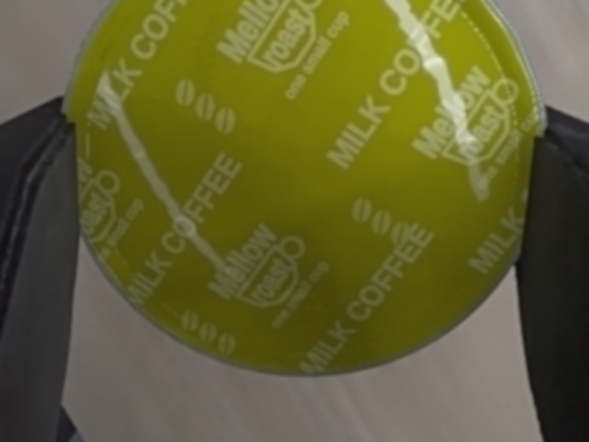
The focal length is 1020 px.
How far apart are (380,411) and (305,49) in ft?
0.47

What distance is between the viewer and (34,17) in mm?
218

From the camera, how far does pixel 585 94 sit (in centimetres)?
21.3

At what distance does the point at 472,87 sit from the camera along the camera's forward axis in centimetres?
10.8

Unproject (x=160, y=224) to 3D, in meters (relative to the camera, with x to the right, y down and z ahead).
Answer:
(-0.015, 0.000, 0.114)

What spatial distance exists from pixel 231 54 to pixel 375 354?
39 millimetres

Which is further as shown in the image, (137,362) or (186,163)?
(137,362)

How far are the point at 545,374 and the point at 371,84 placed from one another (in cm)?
3.5

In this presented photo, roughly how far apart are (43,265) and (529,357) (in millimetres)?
52

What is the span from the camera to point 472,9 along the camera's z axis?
105 millimetres

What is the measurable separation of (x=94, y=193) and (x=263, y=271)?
2.1cm

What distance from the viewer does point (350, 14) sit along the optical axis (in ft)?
0.34

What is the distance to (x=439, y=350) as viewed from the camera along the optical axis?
22.9cm

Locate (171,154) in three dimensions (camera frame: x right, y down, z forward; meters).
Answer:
(-0.013, -0.007, 0.111)

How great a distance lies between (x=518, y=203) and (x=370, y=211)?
16 mm

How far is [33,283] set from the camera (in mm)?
90

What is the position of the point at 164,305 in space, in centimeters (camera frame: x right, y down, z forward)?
(-1.5, 1.0, 11.9)

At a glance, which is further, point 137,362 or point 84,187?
point 137,362

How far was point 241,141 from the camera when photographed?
0.11m

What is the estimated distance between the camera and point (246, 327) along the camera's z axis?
11.9cm
